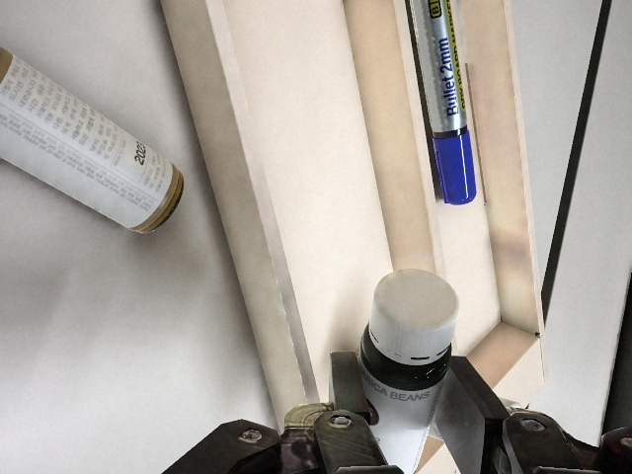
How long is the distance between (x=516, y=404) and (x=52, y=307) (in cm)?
16.3

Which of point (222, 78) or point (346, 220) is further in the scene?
point (346, 220)

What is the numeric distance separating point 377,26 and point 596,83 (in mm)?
291

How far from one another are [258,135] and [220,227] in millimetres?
38

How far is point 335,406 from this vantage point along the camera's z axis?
0.438 feet

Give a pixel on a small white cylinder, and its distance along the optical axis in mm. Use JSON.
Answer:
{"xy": [117, 166], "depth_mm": 158}

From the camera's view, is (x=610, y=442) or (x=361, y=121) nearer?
(x=610, y=442)

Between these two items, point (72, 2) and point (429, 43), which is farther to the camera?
point (429, 43)

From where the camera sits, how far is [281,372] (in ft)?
0.716

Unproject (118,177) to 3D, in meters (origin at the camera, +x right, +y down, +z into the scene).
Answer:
(-0.054, -0.016, 0.158)

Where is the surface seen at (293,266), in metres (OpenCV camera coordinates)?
(-0.009, 0.012, 0.236)

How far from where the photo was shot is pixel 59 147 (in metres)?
0.148

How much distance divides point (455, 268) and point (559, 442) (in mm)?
211

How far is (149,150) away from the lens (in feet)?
0.555

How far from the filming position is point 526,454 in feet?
0.359

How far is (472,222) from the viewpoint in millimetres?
331

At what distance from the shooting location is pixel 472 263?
334 millimetres

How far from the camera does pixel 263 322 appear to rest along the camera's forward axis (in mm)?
215
